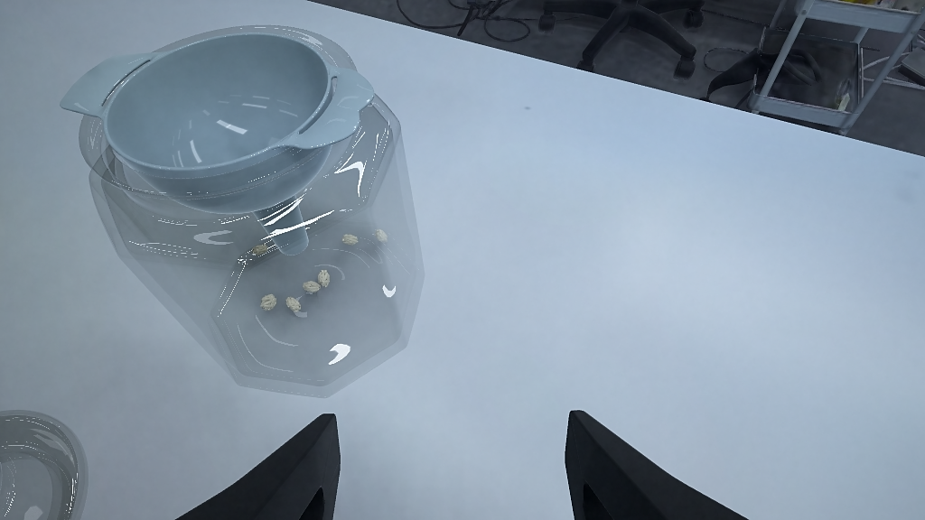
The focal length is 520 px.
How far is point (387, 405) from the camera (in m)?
0.256
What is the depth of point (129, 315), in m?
0.293
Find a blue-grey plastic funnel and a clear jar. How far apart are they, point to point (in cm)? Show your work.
Blue-grey plastic funnel: at (196, 120), depth: about 21.6 cm
Clear jar: at (237, 264), depth: about 17.0 cm
Offset across the image: about 7.0 cm
Depth offset = 21.6 - 17.0 = 4.6 cm
Straight-line distance = sqrt(offset across the image^2 + depth offset^2) = sqrt(7.0^2 + 4.6^2) = 8.4 cm
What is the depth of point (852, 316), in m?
0.275
